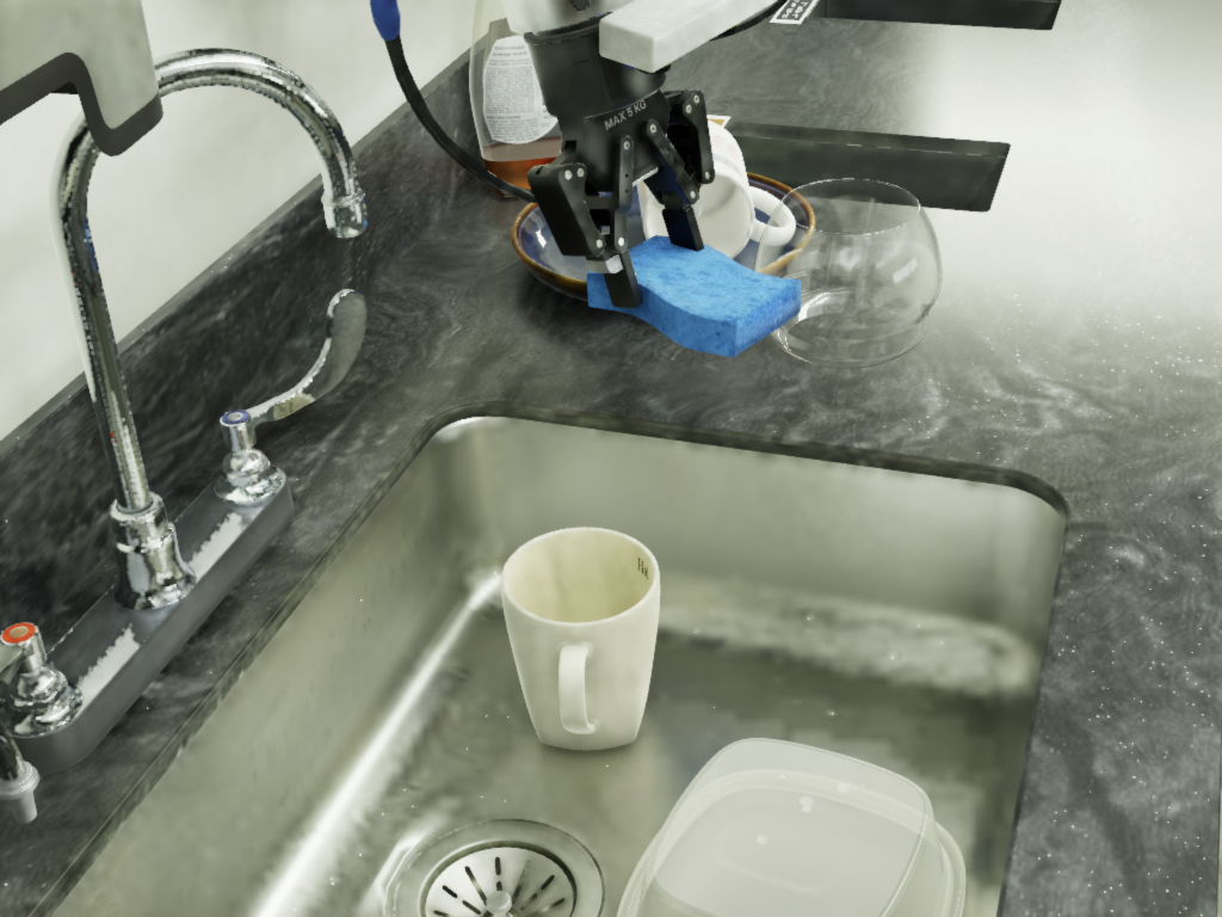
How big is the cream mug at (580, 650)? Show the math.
Actual size: about 13.3 cm
Edges: (580, 527), (580, 749)
Size in pixels = 749 - 527 = 222 px
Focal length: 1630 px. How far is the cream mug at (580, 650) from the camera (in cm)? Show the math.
Depth = focal length * actual size / size in pixels = 1630 * 13.3 / 222 = 97.7 cm
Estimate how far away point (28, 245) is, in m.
0.841
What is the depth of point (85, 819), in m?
0.750
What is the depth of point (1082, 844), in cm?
71.0
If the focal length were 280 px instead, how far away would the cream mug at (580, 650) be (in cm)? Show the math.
Depth = focal length * actual size / size in pixels = 280 * 13.3 / 222 = 16.8 cm
